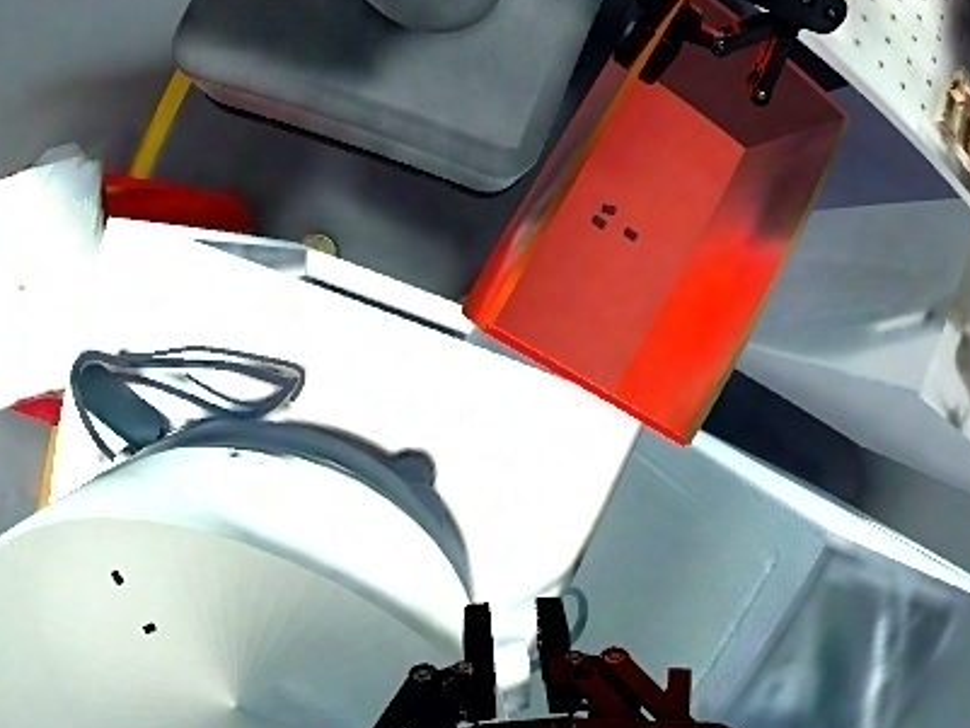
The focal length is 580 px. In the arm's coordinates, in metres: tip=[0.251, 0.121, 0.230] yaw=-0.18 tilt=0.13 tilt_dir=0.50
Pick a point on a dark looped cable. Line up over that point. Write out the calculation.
Dark looped cable: at (136, 412)
Where the gripper would land: (462, 451)
Offset right in the image ≈ -0.185 m
Offset up in the image ≈ 0.045 m
Image right, in the arm's axes = (cos(yaw), sin(yaw)) = (cos(-0.18), sin(-0.18)) = (0.984, -0.179)
Image up, in the arm's axes = (-sin(yaw), cos(yaw)) = (0.179, 0.984)
Move = offset right * image right + offset up * image up = -0.185 * (0.984, -0.179) + 0.045 * (0.179, 0.984) = (-0.174, 0.077) m
Target = tip + move = (0.251, 0.121) + (-0.174, 0.077) = (0.077, 0.198) m
Length of the move = sqrt((-0.174)^2 + 0.077^2) = 0.190 m
Lined up already (within 0.02 m)? 0.190 >= 0.02, so no
